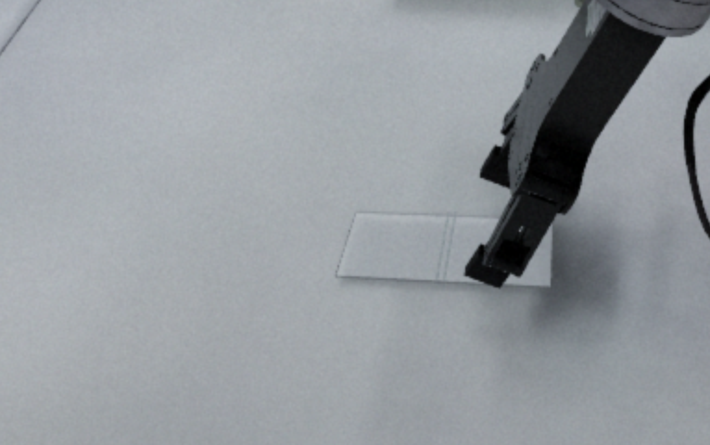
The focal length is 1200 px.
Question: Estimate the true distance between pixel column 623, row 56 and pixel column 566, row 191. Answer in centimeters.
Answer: 6.3 cm

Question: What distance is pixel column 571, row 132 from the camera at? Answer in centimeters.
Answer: 52.3 cm

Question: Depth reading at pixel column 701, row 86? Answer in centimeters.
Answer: 52.2 cm

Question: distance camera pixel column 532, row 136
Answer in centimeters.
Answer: 52.9 cm

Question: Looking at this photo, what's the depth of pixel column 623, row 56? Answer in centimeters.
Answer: 49.4 cm

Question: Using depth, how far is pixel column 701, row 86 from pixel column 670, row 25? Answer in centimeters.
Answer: 5.8 cm

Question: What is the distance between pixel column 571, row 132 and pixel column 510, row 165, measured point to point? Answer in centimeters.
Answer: 3.6 cm

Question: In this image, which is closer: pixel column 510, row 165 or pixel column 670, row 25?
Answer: Pixel column 670, row 25

